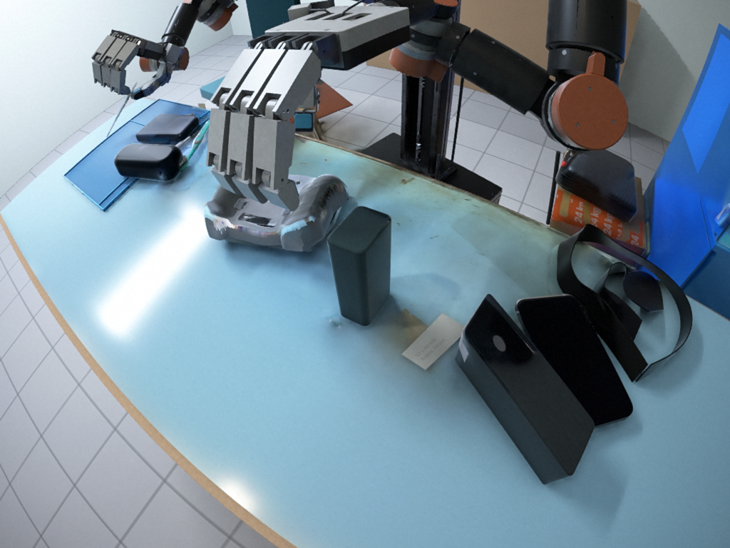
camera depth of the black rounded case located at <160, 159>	20.6 inches
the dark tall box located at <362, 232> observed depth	11.8 inches
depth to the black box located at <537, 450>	10.4 inches
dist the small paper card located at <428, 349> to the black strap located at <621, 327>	8.3 inches
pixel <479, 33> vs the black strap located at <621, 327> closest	the black strap located at <621, 327>
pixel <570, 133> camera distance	14.0 inches
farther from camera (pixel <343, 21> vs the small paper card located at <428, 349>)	the small paper card located at <428, 349>
